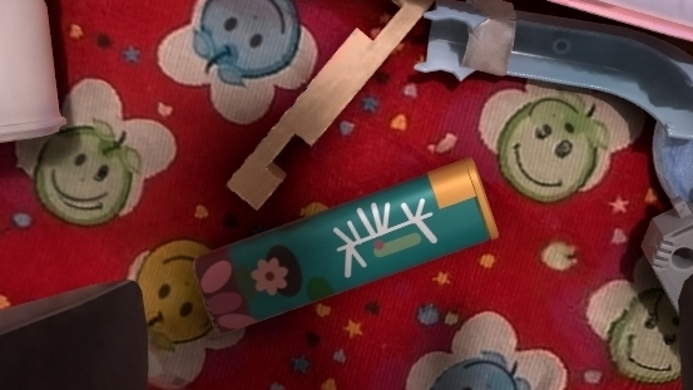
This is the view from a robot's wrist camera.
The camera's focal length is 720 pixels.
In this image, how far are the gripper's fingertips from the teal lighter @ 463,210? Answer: 101 mm
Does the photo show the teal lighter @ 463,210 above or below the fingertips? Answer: Above
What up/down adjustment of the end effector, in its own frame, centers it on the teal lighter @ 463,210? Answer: 30 mm down
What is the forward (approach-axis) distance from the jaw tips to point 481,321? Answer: 100 mm
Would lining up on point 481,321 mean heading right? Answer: Yes
